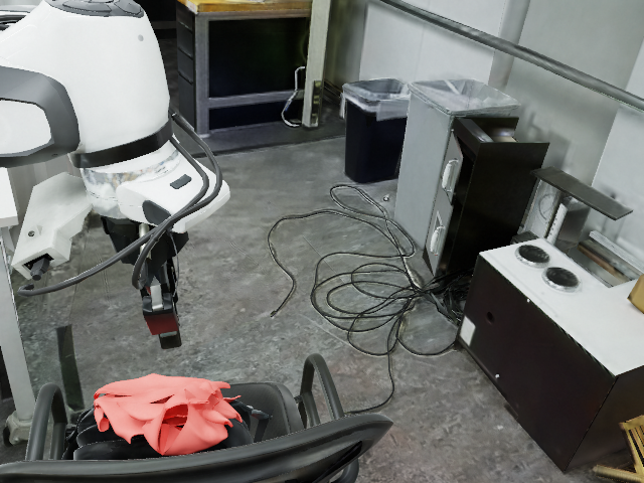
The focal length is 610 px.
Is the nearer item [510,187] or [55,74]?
[55,74]

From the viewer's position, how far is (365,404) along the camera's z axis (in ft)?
6.792

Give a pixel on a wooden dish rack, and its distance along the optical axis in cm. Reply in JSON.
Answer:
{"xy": [633, 469], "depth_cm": 183.3}

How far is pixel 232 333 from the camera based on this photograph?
229.7cm

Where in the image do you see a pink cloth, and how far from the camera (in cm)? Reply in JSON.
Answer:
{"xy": [142, 412], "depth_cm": 83.0}

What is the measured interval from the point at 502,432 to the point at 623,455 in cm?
39.4

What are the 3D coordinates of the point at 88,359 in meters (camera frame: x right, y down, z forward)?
(-0.815, 0.412, 2.115)

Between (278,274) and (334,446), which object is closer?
(334,446)

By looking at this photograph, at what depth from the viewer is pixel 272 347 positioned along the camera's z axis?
7.395 feet

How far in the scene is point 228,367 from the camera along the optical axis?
7.048ft

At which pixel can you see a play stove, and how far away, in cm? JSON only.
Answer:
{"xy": [529, 306], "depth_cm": 191.8}

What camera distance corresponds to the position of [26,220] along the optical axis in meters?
0.543

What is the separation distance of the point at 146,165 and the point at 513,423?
1877 mm

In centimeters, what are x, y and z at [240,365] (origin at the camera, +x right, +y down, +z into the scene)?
(-28.8, 44.2, 216.2)

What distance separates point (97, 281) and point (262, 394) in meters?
1.299

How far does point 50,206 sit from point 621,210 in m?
2.044

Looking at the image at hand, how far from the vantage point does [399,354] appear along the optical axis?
2.289 m

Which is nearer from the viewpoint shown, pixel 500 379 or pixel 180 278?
pixel 500 379

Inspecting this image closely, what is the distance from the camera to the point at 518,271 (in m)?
2.027

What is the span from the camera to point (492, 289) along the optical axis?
206.3cm
